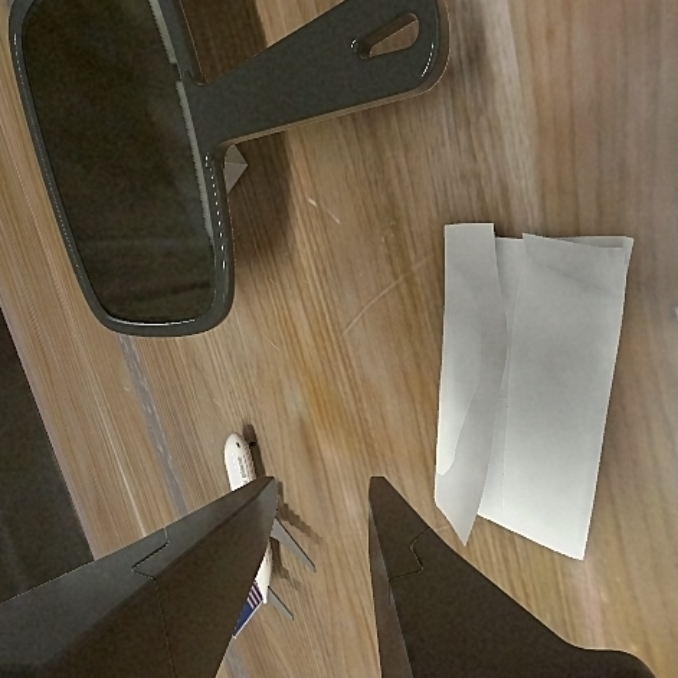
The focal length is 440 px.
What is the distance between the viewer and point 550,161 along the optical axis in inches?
6.30

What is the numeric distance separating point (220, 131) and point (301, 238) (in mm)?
82

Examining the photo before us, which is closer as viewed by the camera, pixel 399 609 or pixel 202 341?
pixel 399 609

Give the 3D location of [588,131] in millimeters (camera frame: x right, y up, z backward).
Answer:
(93, 77, -150)

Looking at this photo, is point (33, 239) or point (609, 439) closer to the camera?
point (609, 439)

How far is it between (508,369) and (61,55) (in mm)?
270

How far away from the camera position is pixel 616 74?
13.9cm

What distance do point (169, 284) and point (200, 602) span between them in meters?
0.179

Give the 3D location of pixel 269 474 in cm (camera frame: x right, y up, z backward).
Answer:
(-4.8, -9.9, -33.4)

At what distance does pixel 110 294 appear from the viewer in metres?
0.276

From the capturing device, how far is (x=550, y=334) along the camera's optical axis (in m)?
0.164

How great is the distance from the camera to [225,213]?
195 mm

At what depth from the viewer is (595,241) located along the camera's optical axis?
0.157 meters

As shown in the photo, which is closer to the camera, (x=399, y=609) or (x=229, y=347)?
(x=399, y=609)

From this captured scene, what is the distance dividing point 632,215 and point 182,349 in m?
0.314

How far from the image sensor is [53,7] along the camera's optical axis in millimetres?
225

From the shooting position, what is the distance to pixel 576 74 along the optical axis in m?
0.147
